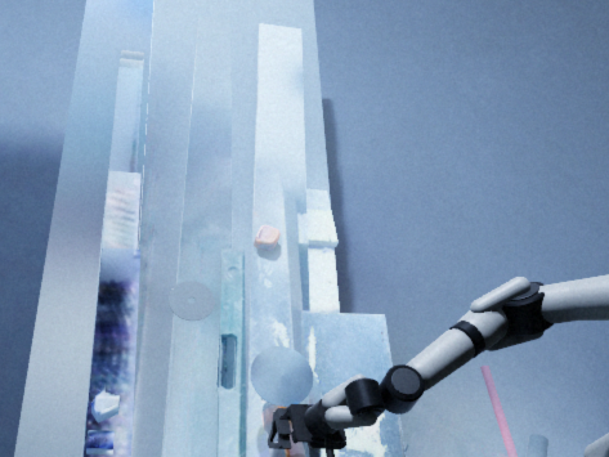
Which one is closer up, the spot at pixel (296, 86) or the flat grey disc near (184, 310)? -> the flat grey disc near (184, 310)
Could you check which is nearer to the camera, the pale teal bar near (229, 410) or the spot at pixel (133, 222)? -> the spot at pixel (133, 222)
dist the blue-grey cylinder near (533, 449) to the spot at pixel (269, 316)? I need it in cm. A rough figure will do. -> 122 cm
